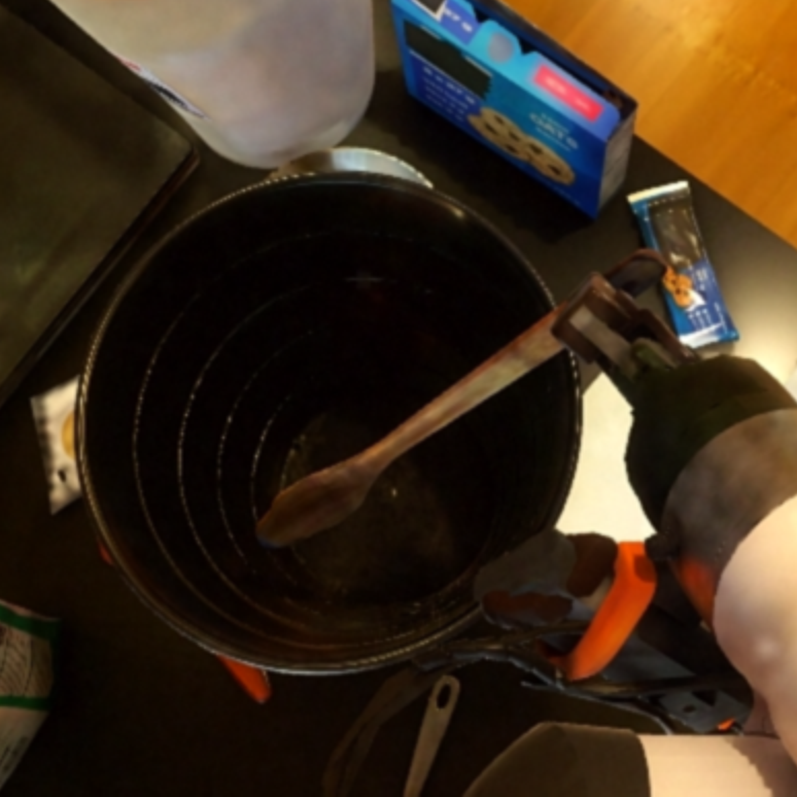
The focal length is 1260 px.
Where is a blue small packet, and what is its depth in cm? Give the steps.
Location: (697, 274)
Endpoints: (656, 187), (709, 341)
Size in the image = sqrt((709 - 656)^2 + (341 - 187)^2) = 163 px
Actual size ≈ 13.3 cm
Distance from the camera = focal length * actual size / size in the image = 1260 * 13.3 / 163 = 102.8 cm
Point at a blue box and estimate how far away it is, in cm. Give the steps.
Location: (587, 116)
Endpoints: (391, 0), (625, 172)
Size in the image = sqrt((625 - 391)^2 + (172 - 0)^2) = 290 px
Actual size ≈ 21.4 cm
Distance from the camera = focal length * actual size / size in the image = 1260 * 21.4 / 290 = 93.0 cm
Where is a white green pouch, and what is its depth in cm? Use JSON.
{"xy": [13, 666], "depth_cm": 82.0}
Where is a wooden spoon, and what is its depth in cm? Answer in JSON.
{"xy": [320, 503], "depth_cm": 73.0}
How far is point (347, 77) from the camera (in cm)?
93.3
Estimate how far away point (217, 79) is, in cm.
82.3
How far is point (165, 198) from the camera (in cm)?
100.7
